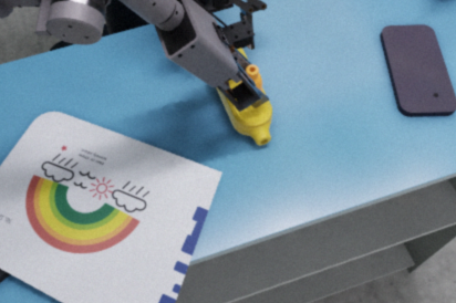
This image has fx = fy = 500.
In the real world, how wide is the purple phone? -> 3.4in.
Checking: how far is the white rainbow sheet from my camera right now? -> 26.1in.
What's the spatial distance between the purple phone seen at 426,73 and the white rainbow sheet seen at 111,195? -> 19.4in.
